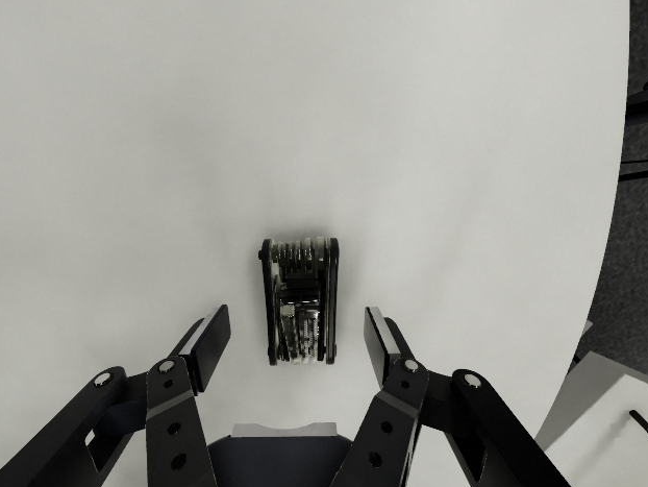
What is the depth value of pixel 590,174? Answer: 14.6 cm
How far apart, point to point, are the black multitool at 307,303 and pixel 366,211? Answer: 6.6 cm
Measure the straight-line distance from pixel 312,374 to pixel 170,115. Answer: 19.8 cm
From this vantage point, how far off is pixel 170,115? Answer: 12.1 cm
Is pixel 78,230 further away from the camera than pixel 312,374? Answer: No
Pixel 14,142 to pixel 78,230, how far? Answer: 5.7 cm
How far from pixel 590,174 is pixel 572,96? Answer: 4.8 cm
